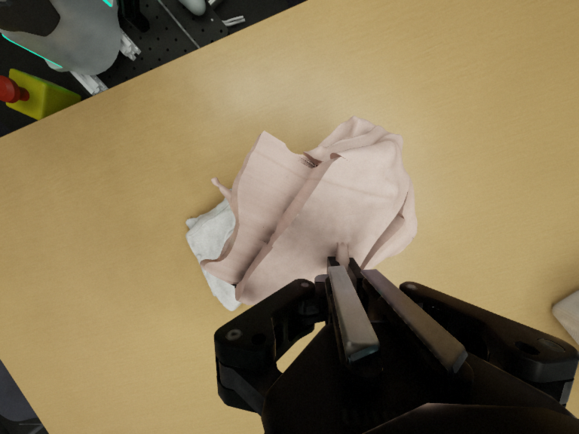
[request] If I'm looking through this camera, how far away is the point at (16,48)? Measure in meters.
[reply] 0.437
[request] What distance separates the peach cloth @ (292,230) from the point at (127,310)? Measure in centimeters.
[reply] 49.1
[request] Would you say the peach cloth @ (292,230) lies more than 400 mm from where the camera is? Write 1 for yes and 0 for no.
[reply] 0
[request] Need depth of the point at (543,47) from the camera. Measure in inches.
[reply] 12.1
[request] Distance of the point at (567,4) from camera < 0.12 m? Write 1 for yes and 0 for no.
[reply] 0
